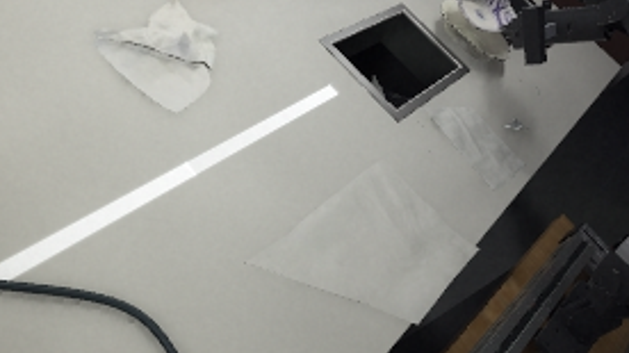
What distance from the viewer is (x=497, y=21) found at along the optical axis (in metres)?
1.269

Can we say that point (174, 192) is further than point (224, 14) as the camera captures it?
No

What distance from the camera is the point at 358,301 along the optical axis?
0.750m

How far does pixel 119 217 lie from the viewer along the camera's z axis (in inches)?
25.80

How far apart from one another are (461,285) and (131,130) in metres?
1.633

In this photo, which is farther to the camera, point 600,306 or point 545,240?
point 545,240

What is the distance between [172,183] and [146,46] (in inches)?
8.45

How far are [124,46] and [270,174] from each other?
0.245 metres

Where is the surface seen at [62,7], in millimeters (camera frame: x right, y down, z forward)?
(-317, -212, 786)

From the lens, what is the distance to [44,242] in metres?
0.598

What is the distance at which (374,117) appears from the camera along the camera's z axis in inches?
38.56

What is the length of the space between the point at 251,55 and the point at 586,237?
707 mm

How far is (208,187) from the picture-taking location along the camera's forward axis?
0.738 meters

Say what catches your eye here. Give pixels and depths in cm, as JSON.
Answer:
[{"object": "purple patterned paper bowl", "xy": [493, 3], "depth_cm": 127.3}, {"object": "crumpled white paper towel", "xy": [165, 23], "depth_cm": 84.6}, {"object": "black cord", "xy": [28, 290], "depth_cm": 55.6}, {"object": "white thin paper towel", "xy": [488, 165], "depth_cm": 105.2}, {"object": "large white paper towel", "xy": [361, 242], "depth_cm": 80.8}]

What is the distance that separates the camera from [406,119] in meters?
1.018

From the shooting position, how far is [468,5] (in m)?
1.248

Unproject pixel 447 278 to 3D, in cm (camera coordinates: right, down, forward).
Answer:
(17.3, 13.4, 84.8)

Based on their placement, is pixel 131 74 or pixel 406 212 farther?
pixel 406 212
